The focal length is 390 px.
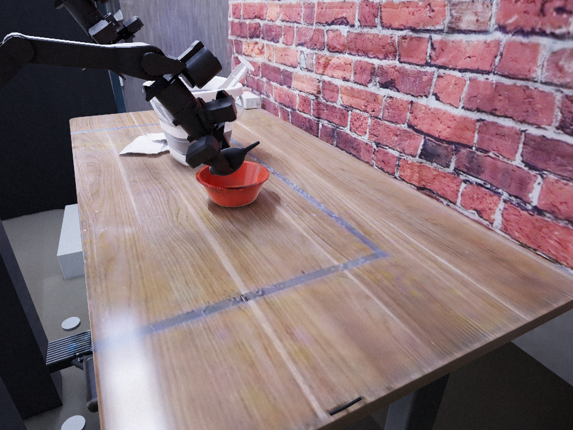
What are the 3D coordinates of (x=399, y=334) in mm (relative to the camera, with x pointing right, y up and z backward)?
(155, -164, -536)

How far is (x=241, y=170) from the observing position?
0.935 m

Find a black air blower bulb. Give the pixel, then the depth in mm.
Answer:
[236,153], 789 mm

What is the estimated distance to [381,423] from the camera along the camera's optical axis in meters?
1.339

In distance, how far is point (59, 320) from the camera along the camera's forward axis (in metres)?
1.740

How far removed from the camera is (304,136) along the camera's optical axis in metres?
1.322

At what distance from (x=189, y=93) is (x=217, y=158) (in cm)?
13.1

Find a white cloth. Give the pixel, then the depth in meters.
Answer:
(139,145), 1.184 meters

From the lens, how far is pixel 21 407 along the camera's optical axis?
4.262 feet

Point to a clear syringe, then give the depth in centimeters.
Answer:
[244, 68], 100.2 centimeters

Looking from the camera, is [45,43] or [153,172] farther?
[153,172]

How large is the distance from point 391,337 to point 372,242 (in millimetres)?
240

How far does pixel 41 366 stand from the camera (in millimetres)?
1269

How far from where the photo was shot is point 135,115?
1.524 meters

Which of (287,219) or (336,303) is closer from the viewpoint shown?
(336,303)

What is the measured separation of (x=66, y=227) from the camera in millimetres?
2161

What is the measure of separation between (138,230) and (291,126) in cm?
80.3

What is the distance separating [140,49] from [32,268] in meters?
1.908

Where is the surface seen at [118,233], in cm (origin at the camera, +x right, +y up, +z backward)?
(-32.7, -3.5, -75.6)

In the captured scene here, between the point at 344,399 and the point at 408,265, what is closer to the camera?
the point at 344,399
